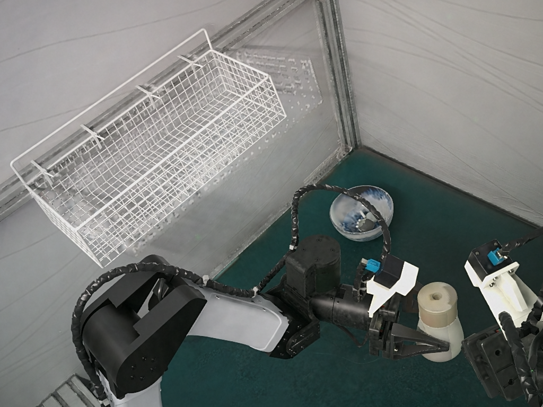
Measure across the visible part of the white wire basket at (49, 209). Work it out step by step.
True size ≈ 36.2 cm
Edges: (50, 220), (241, 62)
Apparent size = √((241 − 50)² + (220 − 62)²) = 248 px
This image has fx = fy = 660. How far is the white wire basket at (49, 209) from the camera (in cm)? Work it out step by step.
Depth = focal length × true size ÷ apparent size = 660 × 36.2 ÷ 248 = 96.3 cm
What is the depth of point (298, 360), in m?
1.079
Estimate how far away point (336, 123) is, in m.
1.397
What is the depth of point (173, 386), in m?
1.096
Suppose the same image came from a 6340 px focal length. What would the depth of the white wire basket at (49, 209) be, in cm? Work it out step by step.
Depth = focal length × true size ÷ apparent size = 6340 × 36.2 ÷ 248 = 925.4 cm
